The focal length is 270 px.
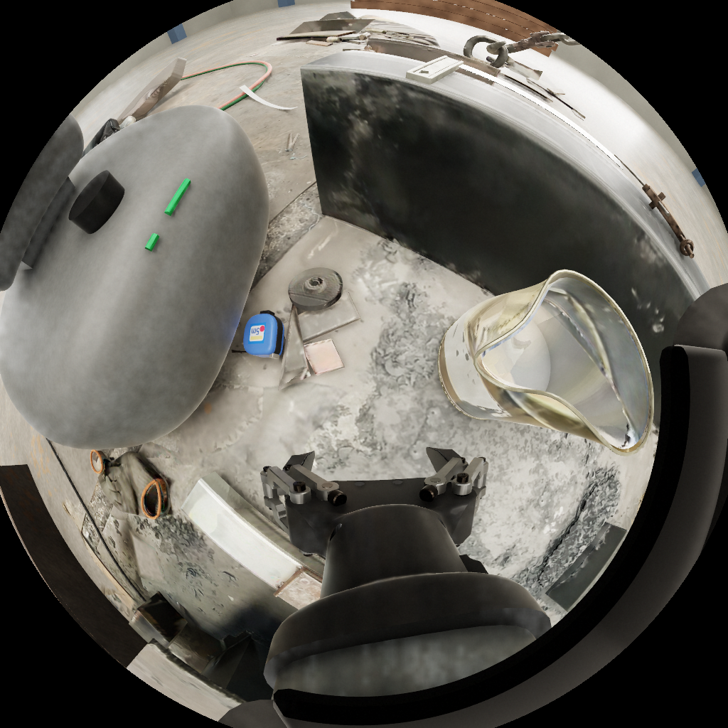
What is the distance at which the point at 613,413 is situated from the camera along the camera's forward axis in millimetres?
177

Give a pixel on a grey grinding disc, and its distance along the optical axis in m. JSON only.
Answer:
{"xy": [328, 289], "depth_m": 0.374}

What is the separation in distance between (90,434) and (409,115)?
1.485 ft

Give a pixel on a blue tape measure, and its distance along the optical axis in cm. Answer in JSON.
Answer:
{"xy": [261, 342], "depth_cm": 34.6}

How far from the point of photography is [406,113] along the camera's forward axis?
0.182 metres

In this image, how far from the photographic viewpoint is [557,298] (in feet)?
0.796

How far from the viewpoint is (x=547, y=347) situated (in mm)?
308

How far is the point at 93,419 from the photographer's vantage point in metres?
0.153

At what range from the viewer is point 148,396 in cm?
20.0

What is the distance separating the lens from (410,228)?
359mm

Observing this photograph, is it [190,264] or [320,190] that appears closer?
[190,264]

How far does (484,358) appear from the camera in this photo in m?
0.320

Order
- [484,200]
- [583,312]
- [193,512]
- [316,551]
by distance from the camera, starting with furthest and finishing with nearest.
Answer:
[193,512] → [484,200] → [583,312] → [316,551]

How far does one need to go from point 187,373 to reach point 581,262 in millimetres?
477

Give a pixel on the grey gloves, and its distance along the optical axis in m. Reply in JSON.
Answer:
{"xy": [119, 476], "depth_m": 0.312}

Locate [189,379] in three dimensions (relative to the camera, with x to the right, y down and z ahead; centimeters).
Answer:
(-19.5, 1.7, 25.3)

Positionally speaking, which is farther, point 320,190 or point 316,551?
point 320,190

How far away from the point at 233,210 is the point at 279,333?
0.177 m

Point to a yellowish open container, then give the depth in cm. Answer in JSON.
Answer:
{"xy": [529, 362], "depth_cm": 30.9}

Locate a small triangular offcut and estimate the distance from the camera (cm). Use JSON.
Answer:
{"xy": [291, 362], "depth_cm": 35.3}

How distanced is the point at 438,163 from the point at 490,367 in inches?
10.09

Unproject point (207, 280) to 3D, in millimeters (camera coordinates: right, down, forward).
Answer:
(-160, -86, 232)
